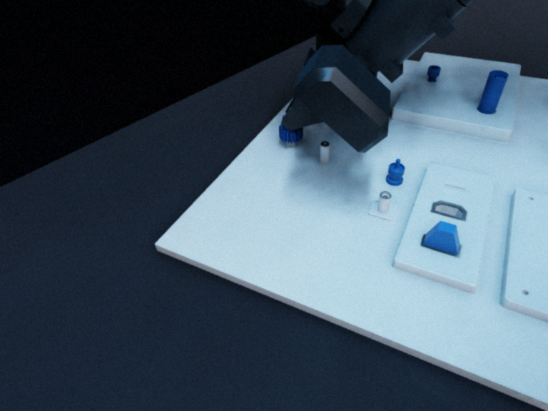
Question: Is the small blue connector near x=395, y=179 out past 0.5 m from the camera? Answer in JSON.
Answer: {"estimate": false}

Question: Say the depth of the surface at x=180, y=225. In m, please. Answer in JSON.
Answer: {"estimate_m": 0.297}

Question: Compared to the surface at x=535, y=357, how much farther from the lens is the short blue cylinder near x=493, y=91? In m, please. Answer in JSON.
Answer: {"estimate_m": 0.141}

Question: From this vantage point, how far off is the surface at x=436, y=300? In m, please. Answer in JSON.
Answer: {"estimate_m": 0.238}

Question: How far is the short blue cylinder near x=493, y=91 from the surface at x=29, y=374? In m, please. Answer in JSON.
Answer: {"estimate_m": 0.414}

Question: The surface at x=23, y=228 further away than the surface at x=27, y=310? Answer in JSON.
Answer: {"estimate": true}

